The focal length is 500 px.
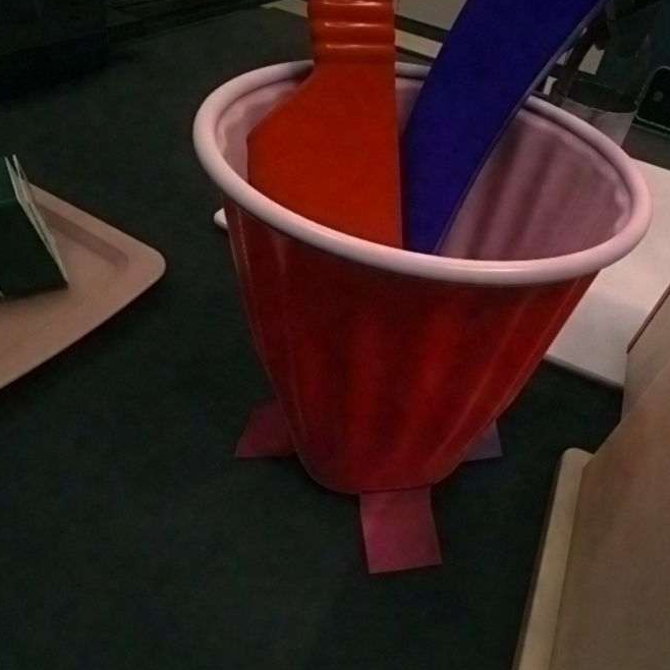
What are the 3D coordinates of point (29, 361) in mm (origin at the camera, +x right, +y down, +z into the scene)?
(-103, 11, 187)

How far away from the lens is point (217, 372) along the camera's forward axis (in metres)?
0.203

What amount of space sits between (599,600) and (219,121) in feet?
0.461

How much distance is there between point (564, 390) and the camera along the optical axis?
0.677 feet

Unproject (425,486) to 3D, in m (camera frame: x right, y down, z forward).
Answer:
(0.031, 0.051, 0.159)

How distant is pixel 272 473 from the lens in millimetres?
171

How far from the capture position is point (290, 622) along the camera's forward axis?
0.448 ft

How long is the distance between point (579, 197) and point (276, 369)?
0.091 meters

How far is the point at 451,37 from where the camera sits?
13.2cm

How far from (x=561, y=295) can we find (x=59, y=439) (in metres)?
0.166

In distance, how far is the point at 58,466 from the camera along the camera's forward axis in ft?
0.559

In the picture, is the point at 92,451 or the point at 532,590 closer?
the point at 532,590

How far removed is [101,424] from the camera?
0.183 metres

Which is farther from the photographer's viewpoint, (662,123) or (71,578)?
(662,123)

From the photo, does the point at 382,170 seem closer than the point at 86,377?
Yes

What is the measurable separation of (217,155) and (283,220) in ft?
0.076

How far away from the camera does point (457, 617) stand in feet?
0.451

